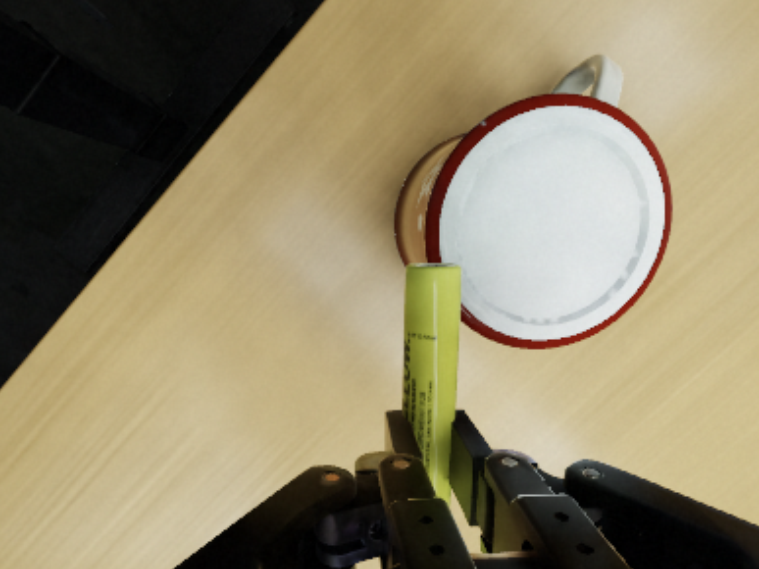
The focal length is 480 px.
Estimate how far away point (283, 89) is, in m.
0.247
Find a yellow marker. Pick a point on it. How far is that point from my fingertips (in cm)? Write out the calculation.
Where the fingertips would meet: pixel (423, 435), depth ≈ 17.1 cm
Yellow marker: pixel (426, 365), depth ≈ 14.9 cm
Forward = object depth − fingertip depth = 14.9 − 17.1 = -2.2 cm
Right of the fingertips ≈ -0.2 cm
Down from the fingertips ≈ -2.6 cm
Total distance = √(forward² + right² + down²) = √((-2.2)² + (-0.2)² + (-2.6)²) = 3.4 cm
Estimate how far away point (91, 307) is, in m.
0.270
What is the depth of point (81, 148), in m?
0.934
